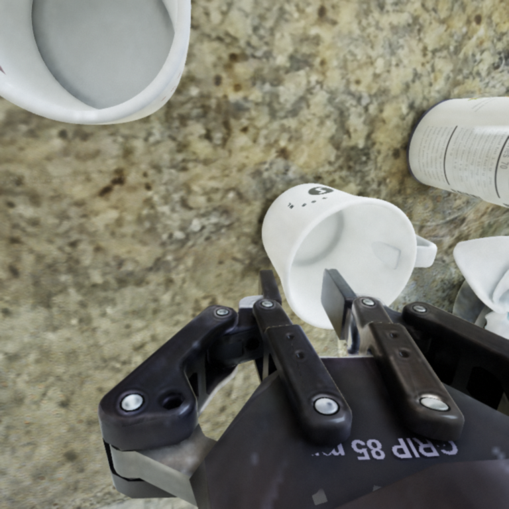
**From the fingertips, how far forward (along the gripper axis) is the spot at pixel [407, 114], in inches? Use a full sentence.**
To be level with the spot at pixel [407, 114], the gripper must still advance 4.9 inches.

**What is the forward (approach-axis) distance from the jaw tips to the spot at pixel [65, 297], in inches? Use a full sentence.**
Along where the gripper points, the separation between its tips and the spot at pixel [65, 297] is 3.3 inches.

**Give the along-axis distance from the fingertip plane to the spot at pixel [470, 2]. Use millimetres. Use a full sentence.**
Projected onto the approach axis, the distance from the fingertips to the spot at pixel [470, 2] comes to 126 millimetres.

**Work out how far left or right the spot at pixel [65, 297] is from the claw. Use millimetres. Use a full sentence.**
The lateral move that lines the hand up with the spot at pixel [65, 297] is 176 millimetres left.

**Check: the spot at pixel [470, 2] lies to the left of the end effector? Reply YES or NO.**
NO

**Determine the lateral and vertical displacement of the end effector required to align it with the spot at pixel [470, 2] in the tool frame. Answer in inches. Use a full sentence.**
The sideways and vertical offset from the gripper's axis to the spot at pixel [470, 2] is 5.9 inches right and 6.9 inches up.

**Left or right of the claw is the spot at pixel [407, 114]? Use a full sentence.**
The spot at pixel [407, 114] is positioned to the gripper's right.

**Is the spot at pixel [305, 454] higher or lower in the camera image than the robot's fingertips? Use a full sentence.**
The spot at pixel [305, 454] is lower in the camera image.

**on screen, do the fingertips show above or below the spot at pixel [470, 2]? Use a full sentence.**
In the photo, the fingertips are below the spot at pixel [470, 2].

